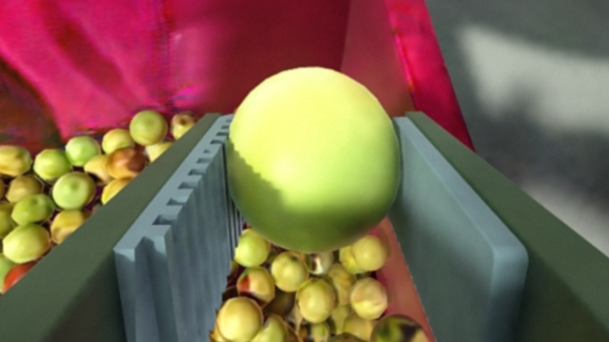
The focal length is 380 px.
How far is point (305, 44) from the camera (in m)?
0.30
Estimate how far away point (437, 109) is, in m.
0.16
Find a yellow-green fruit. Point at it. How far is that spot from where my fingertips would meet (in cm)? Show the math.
Where the fingertips would meet: pixel (314, 167), depth ≈ 8.2 cm
Yellow-green fruit: pixel (327, 164), depth ≈ 5.8 cm
Ahead = object depth - fingertip depth = 5.8 - 8.2 = -2.4 cm
Right of the fingertips ≈ 0.1 cm
Down from the fingertips ≈ -0.3 cm
Straight-line distance = √(ahead² + right² + down²) = √((-2.4)² + 0.1² + (-0.3)²) = 2.4 cm
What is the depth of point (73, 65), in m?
0.26
